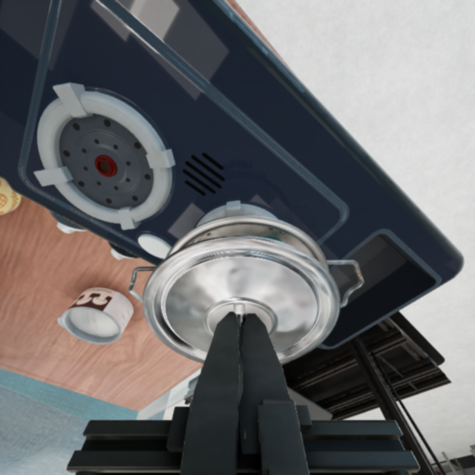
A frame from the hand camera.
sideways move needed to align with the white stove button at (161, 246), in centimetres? Looks like 6.1 centimetres left.
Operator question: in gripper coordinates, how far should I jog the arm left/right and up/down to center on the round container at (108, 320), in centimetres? Go 15.4 centimetres left and 11.6 centimetres down.
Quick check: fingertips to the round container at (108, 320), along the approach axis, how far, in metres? About 0.092 metres, forward only.
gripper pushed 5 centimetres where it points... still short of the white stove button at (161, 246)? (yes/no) yes
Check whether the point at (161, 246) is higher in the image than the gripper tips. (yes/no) Yes.
